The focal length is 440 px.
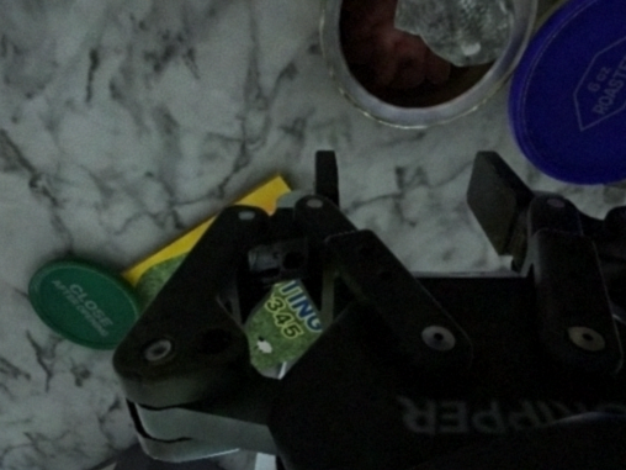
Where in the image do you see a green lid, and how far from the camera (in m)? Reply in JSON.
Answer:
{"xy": [74, 300], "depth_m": 0.328}

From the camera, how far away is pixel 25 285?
0.332m

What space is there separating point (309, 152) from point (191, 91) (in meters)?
0.076

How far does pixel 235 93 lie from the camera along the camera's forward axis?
0.250 metres

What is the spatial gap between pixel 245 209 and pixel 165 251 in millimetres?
203

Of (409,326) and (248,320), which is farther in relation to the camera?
(248,320)

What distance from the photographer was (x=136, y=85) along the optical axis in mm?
249

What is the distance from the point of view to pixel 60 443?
1.461ft

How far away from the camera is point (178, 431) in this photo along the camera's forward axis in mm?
82

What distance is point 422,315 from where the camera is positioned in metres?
0.079

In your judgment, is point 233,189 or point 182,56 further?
point 233,189

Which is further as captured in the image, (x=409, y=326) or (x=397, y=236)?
(x=397, y=236)

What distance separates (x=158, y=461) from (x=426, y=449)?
41.7cm

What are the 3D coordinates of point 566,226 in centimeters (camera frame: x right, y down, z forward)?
(6.4, -0.2, 11.2)

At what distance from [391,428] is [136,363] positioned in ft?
0.143

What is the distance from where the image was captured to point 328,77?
0.244 m

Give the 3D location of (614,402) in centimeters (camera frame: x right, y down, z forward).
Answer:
(4.9, 2.7, 7.1)

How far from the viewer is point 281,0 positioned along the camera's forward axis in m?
0.224
